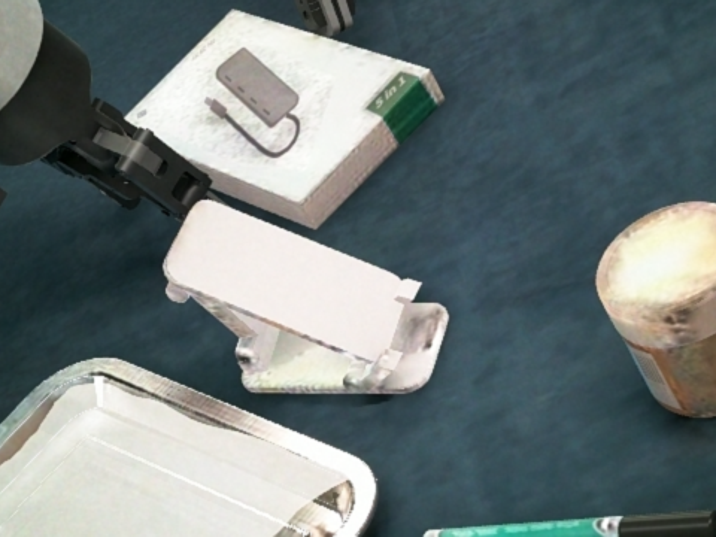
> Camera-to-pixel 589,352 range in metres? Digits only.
1.53
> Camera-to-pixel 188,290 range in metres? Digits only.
1.53
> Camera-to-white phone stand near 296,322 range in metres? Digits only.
1.54
